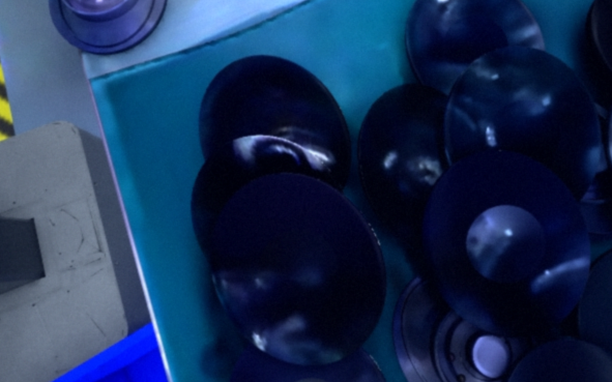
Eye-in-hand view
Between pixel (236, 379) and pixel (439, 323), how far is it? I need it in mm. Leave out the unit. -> 90
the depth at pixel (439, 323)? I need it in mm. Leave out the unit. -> 127
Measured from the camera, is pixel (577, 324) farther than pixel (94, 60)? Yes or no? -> no
